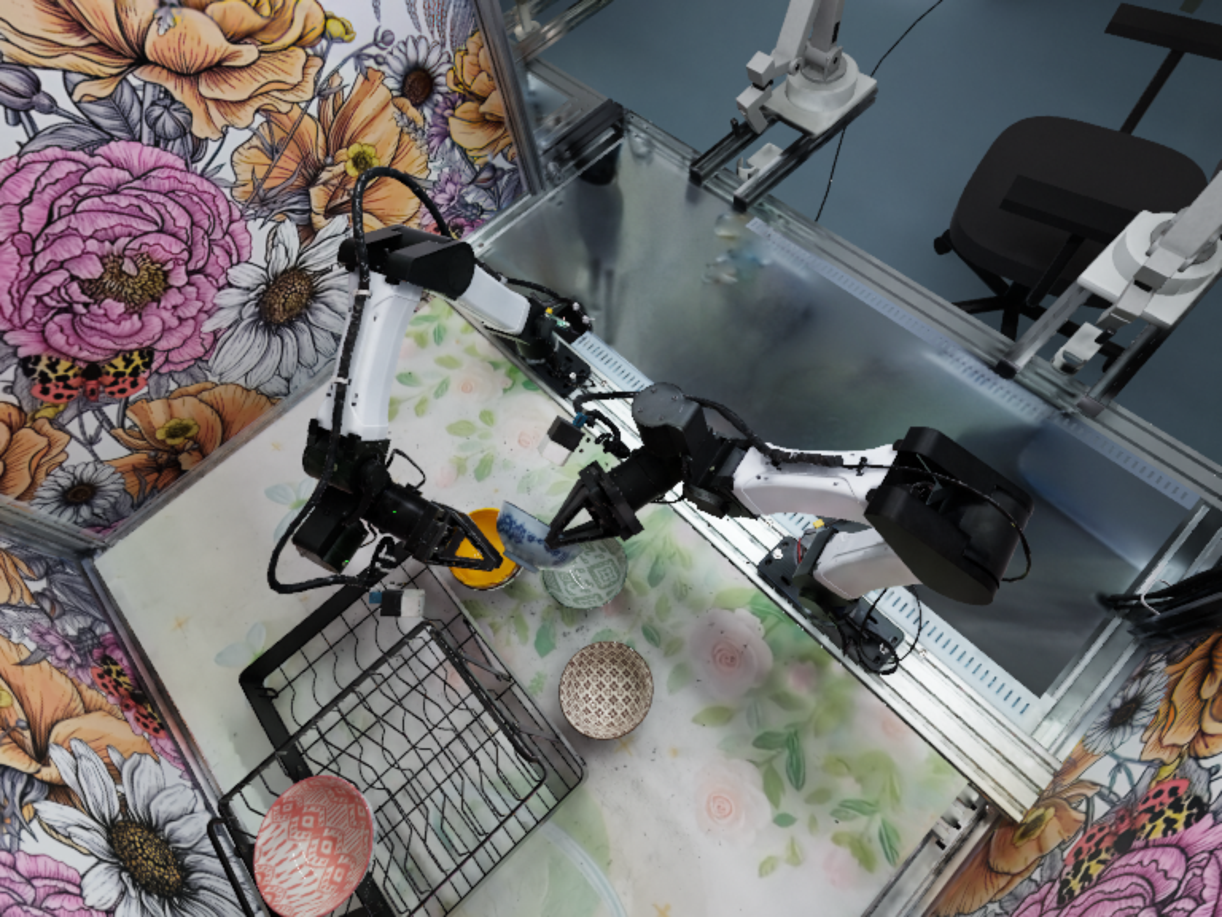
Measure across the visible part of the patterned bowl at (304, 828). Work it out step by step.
Real size ≈ 12.1 cm
Opposite edges: (254, 846), (377, 846)
Size in pixels = 377 - 254 = 123 px
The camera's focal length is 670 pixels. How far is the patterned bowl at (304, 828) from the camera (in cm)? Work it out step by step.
Distance from the camera = focal length × real size / size in pixels = 670 × 12.1 / 123 = 65.9 cm
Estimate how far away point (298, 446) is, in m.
1.12
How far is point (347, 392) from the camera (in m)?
0.71
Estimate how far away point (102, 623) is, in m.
1.03
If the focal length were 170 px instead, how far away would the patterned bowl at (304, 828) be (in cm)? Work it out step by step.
Distance from the camera = focal length × real size / size in pixels = 170 × 12.1 / 123 = 16.7 cm
